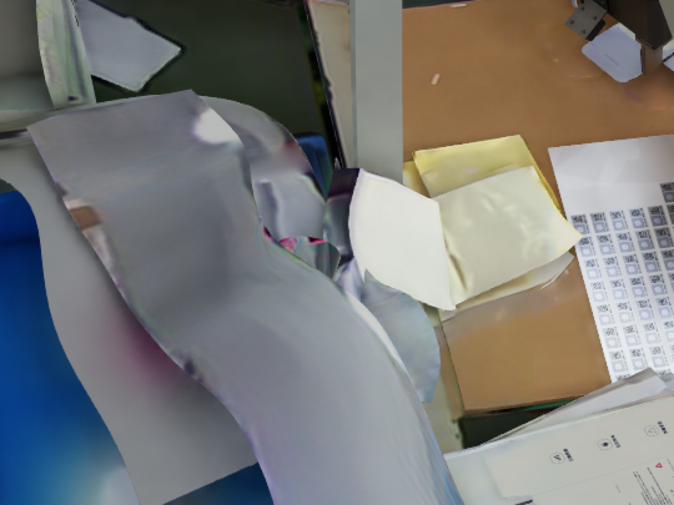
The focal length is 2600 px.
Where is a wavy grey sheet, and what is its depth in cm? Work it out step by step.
Position in the image: (296, 368)
Edges: (177, 365), (311, 266)
Size in pixels = √((311 - 177)² + (365 - 266)²) = 167 px
Real size ≈ 14.0 cm
Depth = focal length · real size / size in pixels = 2600 · 14.0 / 167 = 218.0 cm
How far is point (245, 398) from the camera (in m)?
2.11
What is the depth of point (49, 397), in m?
2.30
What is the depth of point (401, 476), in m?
2.10
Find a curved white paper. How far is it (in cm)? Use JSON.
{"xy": [372, 215], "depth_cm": 233.4}
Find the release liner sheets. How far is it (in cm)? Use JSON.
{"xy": [507, 195], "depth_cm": 241.4}
